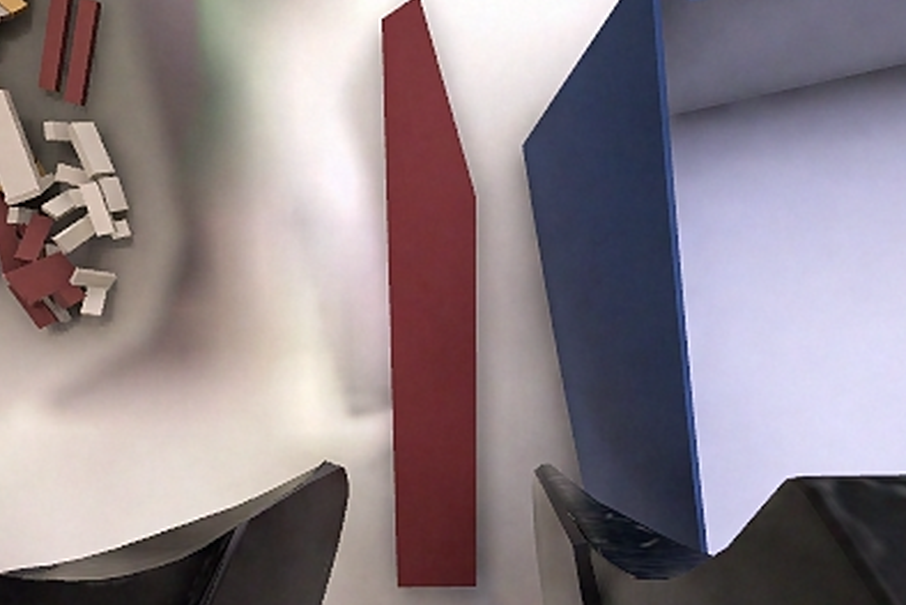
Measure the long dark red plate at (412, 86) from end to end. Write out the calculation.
Actual span ≈ 18.4 cm
Edges: (425, 20), (441, 586)
Span in pixels = √((441 - 425)² + (586 - 20)²) = 566 px
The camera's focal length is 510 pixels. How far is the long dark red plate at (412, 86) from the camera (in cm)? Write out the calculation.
Depth = focal length × actual span / span in pixels = 510 × 18.4 / 566 = 16.6 cm
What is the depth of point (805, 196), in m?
0.165
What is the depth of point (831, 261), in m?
0.167
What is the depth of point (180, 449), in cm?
17.5
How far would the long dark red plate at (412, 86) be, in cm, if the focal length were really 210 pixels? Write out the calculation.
Depth = focal length × actual span / span in pixels = 210 × 18.4 / 566 = 6.8 cm
